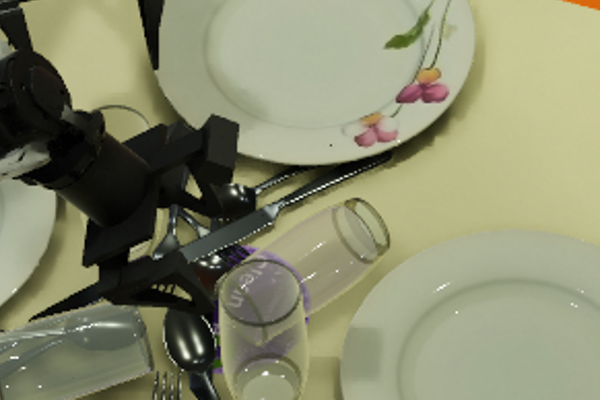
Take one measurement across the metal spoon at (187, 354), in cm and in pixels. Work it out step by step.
True size: about 3.7 cm
Opposite edges: (169, 356), (216, 353)
Apparent size = sqrt((216 - 169)^2 + (356 - 353)^2) = 47 px
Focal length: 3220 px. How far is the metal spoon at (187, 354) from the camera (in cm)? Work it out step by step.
Depth = focal length * true size / apparent size = 3220 * 3.7 / 47 = 253.5 cm
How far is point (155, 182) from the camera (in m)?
2.316
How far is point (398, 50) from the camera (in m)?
2.710
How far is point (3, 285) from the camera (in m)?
2.556
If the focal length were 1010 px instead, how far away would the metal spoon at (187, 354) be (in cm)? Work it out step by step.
Depth = focal length * true size / apparent size = 1010 * 3.7 / 47 = 79.5 cm
